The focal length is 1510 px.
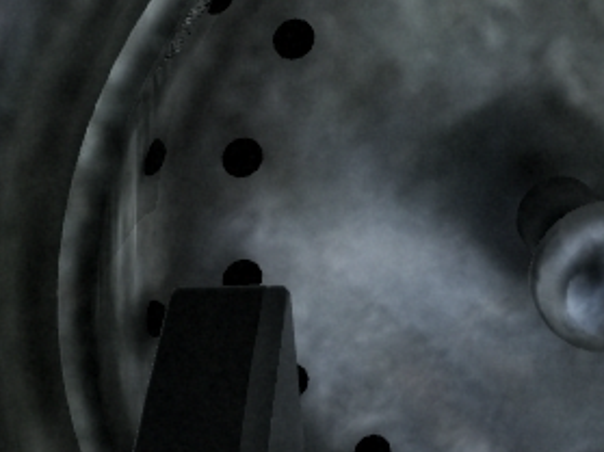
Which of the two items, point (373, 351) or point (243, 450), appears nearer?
point (243, 450)

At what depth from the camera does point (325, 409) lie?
129mm

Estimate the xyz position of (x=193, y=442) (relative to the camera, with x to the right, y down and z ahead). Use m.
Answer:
(-0.006, 0.011, 0.081)

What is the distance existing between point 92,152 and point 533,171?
4.2 centimetres

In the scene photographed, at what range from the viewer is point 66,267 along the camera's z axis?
10.0cm

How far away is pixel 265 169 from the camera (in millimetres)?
120

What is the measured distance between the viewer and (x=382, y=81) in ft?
0.392

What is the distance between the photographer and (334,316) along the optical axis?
0.126 m

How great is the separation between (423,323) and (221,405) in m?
0.048

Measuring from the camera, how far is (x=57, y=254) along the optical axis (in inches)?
4.12

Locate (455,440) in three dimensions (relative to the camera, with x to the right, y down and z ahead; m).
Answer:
(0.013, 0.019, 0.132)

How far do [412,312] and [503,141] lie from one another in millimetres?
17

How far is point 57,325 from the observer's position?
106 millimetres

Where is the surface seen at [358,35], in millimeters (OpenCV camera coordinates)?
(4, -15, 117)

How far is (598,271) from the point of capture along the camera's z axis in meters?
0.110

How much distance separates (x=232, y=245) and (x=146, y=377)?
0.013 metres

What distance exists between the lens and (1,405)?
10.1 centimetres
